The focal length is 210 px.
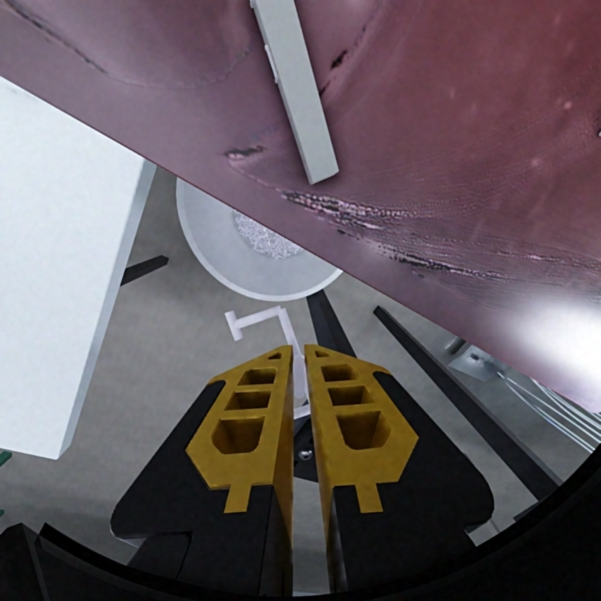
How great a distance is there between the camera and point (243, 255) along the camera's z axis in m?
0.742

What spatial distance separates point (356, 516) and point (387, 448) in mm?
13

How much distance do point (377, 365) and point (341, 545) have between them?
0.158 ft

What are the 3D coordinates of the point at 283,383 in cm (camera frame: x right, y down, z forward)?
(-0.5, 2.5, 6.5)

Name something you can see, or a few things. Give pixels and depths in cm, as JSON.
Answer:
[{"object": "grey bar", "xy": [293, 85], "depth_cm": 9.7}]

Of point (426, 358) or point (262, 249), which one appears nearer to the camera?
point (426, 358)

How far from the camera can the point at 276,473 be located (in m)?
0.041

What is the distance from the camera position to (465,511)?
0.106 ft

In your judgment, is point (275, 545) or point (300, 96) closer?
point (275, 545)

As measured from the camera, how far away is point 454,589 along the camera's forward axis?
0.033ft

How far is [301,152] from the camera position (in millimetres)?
110

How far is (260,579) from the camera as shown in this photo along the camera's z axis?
0.084ft

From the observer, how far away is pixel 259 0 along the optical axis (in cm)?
8.6

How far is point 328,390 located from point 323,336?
14.48 inches

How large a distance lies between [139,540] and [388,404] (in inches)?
2.03

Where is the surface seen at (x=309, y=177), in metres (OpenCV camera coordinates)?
(0.005, -0.068, 0.118)

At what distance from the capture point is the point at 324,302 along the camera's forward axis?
555mm

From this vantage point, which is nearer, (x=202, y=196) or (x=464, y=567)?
(x=464, y=567)
